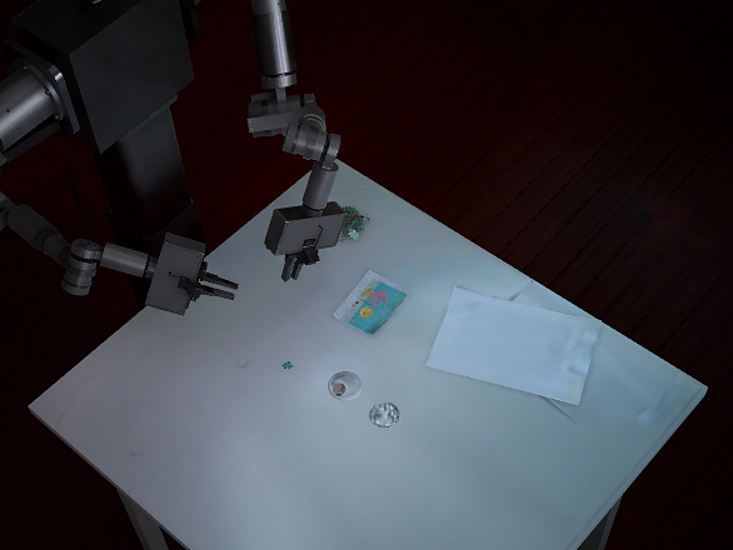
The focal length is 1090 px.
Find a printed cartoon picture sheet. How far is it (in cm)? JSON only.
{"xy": [368, 305], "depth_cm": 227.3}
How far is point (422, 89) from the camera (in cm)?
372.9
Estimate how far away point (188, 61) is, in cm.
223.4
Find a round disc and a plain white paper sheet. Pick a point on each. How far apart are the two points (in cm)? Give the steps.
Round disc: at (348, 389), depth ≈ 215.5 cm
Plain white paper sheet: at (517, 339), depth ≈ 218.2 cm
Gap in the image plane ≈ 35.3 cm
Depth gap = 218.2 - 215.5 = 2.7 cm
Straight-line distance = √(gap in the image plane² + depth gap²) = √(35.3² + 2.7²) = 35.4 cm
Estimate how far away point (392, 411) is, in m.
2.12
